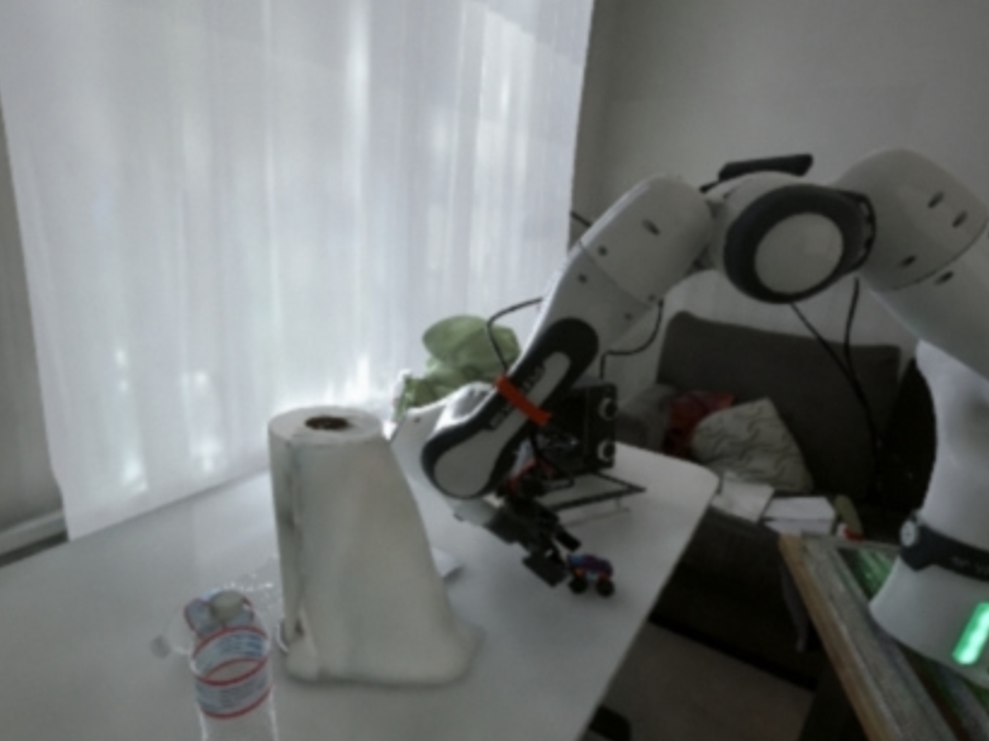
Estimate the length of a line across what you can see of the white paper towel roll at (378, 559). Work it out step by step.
True span ≈ 31.2 cm
Opposite edges: (367, 413), (388, 682)
Apparent span = √((388 - 367)² + (682 - 413)²) = 270 px
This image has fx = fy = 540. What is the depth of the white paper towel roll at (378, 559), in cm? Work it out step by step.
Distance from the camera = focal length · true span / apparent span = 540 · 31.2 / 270 = 62.4 cm
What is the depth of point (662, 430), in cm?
200.0
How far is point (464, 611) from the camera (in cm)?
75.1
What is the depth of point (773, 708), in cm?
154.2
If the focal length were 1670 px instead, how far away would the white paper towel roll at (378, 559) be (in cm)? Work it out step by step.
Distance from the camera = focal length · true span / apparent span = 1670 · 31.2 / 270 = 193.0 cm
